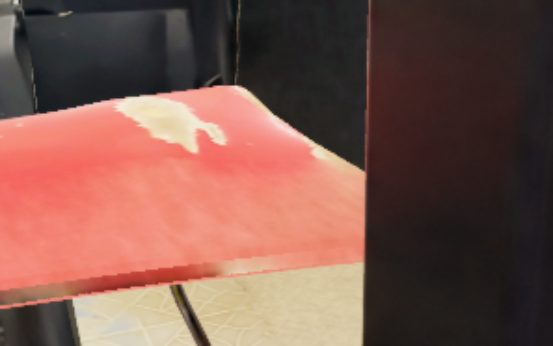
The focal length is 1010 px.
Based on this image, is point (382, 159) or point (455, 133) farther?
point (382, 159)

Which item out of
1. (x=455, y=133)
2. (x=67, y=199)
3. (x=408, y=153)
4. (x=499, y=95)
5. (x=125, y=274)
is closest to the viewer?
(x=499, y=95)

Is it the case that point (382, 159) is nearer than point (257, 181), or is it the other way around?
point (382, 159)

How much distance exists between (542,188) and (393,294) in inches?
6.13

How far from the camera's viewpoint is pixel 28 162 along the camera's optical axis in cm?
96.0

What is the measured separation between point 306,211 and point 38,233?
22.5cm

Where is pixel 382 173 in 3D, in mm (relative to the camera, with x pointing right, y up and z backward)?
(67, -1, -636)

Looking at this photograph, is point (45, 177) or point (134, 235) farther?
point (45, 177)

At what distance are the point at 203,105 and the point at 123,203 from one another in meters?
0.248

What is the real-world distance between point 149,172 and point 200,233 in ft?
0.412

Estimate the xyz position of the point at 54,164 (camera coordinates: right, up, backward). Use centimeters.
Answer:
(-20.7, 0.8, -95.3)

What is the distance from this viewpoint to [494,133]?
0.539 m

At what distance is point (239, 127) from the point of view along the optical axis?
104.3cm

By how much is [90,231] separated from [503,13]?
438 millimetres

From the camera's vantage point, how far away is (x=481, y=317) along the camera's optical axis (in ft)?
1.915

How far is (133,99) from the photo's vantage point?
1110mm

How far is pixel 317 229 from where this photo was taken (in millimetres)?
836

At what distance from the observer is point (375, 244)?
0.662 meters

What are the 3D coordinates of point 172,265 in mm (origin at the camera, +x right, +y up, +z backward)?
(-82, -72, -791)

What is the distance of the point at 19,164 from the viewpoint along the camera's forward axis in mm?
958

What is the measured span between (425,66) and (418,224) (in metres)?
0.101

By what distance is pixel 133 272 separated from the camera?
2.574 ft

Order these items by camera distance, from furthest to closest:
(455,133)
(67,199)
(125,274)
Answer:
(67,199) → (125,274) → (455,133)
